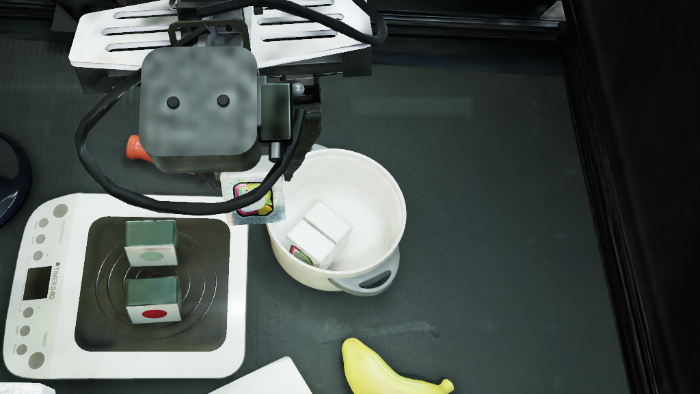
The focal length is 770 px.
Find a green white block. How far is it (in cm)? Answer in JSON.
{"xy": [146, 234], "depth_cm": 58.6}
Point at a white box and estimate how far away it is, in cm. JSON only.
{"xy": [338, 230], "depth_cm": 64.1}
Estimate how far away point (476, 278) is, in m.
0.680
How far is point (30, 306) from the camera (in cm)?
59.6
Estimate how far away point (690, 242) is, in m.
0.603
